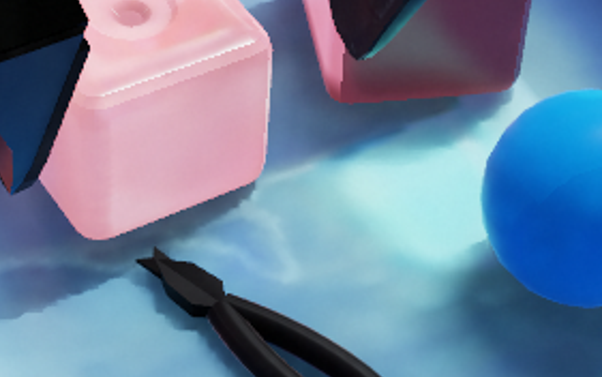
Please report the distance between the lens and the blue ball located at [585, 183]. Round it. Reply in plain English.
=> Roughly 64 cm from the viewpoint.
is the spot at [547, 5] behind the spot at [369, 365] depth-wise
Reply YES or NO.
=> YES
How far back from the lens is the black snips located at [211, 300]? Round it. Reply in plain English.
=> 67 cm, roughly.
Find the distance between the spot at [585, 123] and the camera. Round it. Reply in plain English.
=> Around 65 cm.
Guess how far the spot at [11, 262] is from the lens. Round it. Reply in plain English.
=> 68 cm from the camera.
